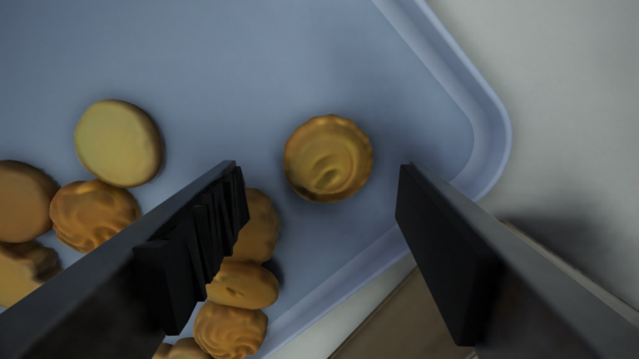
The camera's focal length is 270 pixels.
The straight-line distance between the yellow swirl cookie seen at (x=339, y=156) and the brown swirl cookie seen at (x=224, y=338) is 0.120 meters.
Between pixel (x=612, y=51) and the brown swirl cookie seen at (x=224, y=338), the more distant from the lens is the brown swirl cookie seen at (x=224, y=338).
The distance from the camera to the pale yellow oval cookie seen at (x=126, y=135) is 0.119 meters.
